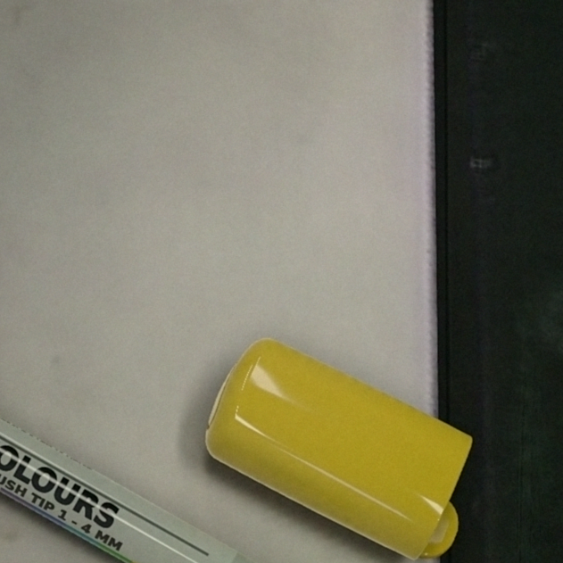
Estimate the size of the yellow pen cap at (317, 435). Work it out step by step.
Physical size ≈ 4.2 cm
Edge pixels: (221, 387), (449, 501)
Size in pixels = √((449 - 221)² + (501 - 387)²) = 255 px
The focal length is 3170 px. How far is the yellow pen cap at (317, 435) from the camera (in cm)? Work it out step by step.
Distance = focal length × physical size / size in pixels = 3170 × 4.2 / 255 = 52.2 cm
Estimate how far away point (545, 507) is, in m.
0.545
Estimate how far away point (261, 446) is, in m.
0.514
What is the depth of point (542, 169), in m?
0.585
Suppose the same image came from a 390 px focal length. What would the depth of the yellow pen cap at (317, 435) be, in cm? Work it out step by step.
Distance = focal length × physical size / size in pixels = 390 × 4.2 / 255 = 6.4 cm
